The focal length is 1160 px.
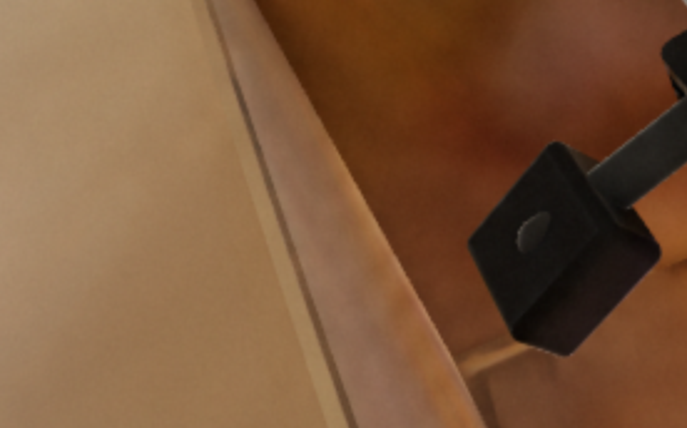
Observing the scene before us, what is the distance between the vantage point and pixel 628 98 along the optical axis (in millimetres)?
456

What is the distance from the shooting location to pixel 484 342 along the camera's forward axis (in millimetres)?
574

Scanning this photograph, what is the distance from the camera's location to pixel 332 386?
0.194 m

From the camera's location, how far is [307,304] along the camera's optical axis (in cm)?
20.8

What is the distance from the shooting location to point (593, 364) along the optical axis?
1.792 ft

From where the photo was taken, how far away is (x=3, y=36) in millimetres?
289

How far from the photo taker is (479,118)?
44.5 cm

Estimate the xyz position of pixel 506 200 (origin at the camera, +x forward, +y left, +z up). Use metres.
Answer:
(0.315, -0.045, 0.004)

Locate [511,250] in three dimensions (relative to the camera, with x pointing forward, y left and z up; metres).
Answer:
(0.307, -0.045, -0.010)

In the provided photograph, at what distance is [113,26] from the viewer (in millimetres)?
273

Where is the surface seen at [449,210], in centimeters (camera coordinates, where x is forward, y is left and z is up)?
(48.5, -4.4, 0.2)

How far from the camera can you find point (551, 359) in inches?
21.90
